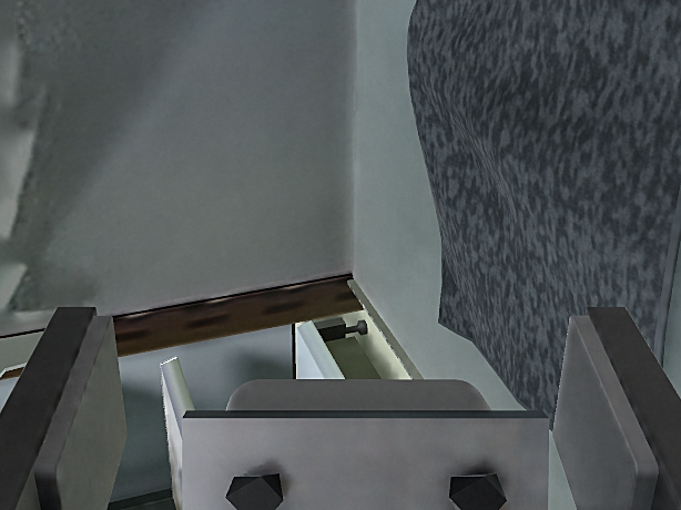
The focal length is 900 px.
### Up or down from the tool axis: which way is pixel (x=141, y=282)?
down

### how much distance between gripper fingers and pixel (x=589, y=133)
15.7 centimetres

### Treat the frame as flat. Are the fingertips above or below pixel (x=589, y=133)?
below

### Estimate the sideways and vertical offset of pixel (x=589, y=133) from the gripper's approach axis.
right by 8.1 centimetres; down by 1.1 centimetres

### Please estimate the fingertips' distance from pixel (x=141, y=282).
40.0 centimetres

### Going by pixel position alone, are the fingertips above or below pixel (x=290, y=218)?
below

